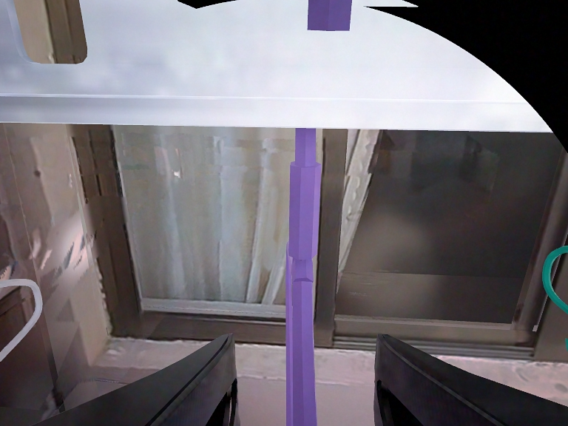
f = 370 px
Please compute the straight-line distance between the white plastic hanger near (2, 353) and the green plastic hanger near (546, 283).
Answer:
46.1 cm
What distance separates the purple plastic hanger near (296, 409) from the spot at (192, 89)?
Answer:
7.2 cm
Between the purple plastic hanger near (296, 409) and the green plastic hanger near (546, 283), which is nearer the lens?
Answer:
The purple plastic hanger
